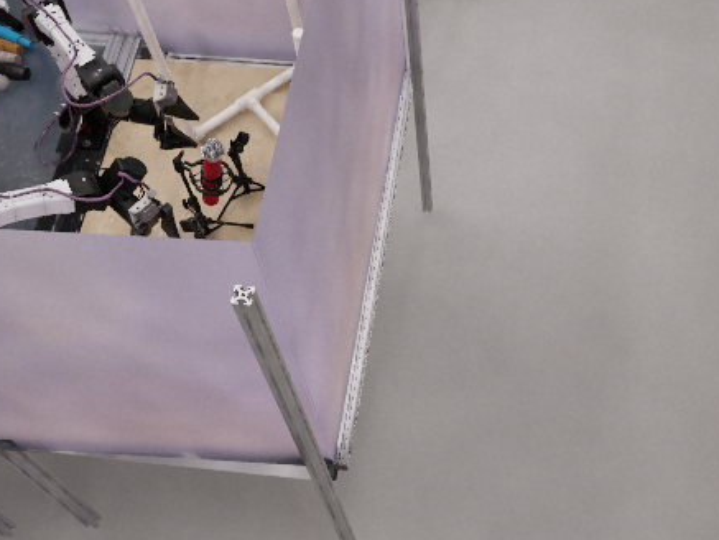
(1) Please compute the straight-line distance between pixel [142, 455] and pixel [5, 320].
A: 0.17 m B: 0.42 m C: 0.67 m D: 0.26 m
Solution: C
(2) whether pixel [326, 303] is farther from the viewer than the white pipe stand @ [254, 96]
A: Yes B: No
Solution: B
(3) The black tripod stand @ [191, 200] to the white pipe stand @ [254, 96], how far?
A: 0.75 m B: 0.45 m
Solution: B
